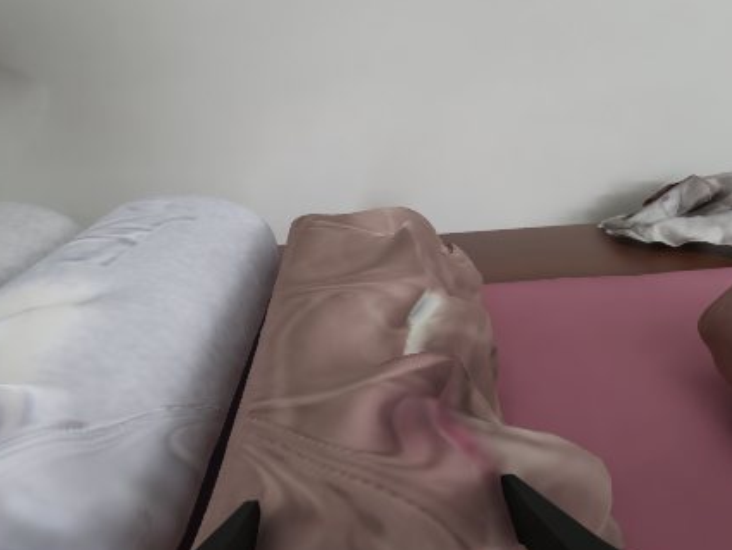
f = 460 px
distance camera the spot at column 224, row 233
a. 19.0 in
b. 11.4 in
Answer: b
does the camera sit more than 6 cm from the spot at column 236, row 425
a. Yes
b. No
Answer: a
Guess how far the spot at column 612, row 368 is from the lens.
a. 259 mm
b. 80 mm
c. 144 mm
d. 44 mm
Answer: a
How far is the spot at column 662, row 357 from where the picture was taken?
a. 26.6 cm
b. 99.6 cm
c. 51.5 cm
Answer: a
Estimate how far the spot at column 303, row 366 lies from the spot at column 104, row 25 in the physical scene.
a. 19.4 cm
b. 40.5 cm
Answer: b
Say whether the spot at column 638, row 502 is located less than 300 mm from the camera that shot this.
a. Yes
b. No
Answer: a
